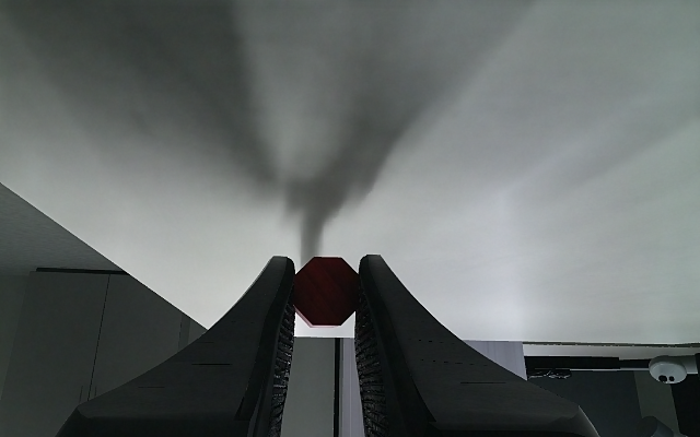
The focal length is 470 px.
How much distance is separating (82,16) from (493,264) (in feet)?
0.609

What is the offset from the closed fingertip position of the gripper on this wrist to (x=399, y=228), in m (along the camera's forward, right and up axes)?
(0.038, 0.023, 0.015)

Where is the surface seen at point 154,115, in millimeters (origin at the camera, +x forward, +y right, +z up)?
(91, -38, 20)

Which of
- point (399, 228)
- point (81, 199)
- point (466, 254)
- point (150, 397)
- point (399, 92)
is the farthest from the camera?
point (466, 254)

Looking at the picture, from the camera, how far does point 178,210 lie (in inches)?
5.69

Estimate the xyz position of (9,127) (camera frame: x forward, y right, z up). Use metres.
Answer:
(0.096, -0.070, 0.019)

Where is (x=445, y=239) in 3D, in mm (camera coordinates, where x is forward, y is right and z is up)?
(173, 35, -8)

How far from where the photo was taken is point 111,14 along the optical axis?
66 mm

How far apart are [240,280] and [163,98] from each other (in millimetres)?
178

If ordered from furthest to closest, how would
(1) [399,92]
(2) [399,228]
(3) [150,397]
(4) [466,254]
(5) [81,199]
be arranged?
(4) [466,254] → (2) [399,228] → (5) [81,199] → (1) [399,92] → (3) [150,397]

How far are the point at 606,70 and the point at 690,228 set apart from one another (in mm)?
113

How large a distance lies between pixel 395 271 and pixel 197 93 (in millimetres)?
160

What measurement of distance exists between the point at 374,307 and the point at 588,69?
5.6 cm

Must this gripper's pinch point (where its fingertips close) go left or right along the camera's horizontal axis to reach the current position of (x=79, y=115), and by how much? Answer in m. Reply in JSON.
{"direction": "left", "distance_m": 0.046}

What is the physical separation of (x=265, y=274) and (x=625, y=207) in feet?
0.350

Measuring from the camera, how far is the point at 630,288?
268 millimetres

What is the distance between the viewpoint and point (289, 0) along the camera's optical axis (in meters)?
0.063

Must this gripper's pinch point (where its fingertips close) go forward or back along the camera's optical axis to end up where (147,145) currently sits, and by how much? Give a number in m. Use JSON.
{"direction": "back", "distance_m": 0.019}

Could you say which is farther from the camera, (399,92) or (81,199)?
(81,199)

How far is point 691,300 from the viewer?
30.8cm

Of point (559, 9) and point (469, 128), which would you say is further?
point (469, 128)

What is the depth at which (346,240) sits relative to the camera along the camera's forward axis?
0.578ft

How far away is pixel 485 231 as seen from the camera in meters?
0.162

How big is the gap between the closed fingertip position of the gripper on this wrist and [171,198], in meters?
0.052

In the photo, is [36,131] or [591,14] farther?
[36,131]

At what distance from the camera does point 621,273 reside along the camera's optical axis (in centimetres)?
22.8

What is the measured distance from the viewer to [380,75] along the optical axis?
7.8 cm
